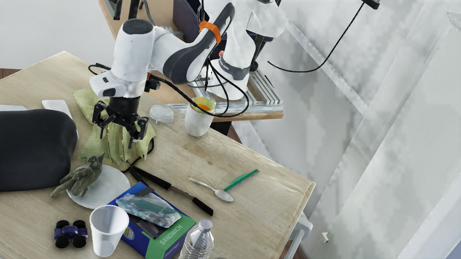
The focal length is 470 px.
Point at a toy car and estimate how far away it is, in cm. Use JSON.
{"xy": [62, 240], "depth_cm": 109.6}
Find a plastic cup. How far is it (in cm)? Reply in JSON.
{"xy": [110, 222], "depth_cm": 113.8}
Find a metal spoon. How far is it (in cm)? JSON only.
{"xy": [220, 195], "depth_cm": 139.9}
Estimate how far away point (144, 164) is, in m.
1.417
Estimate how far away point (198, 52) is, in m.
1.141
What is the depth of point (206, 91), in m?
1.888
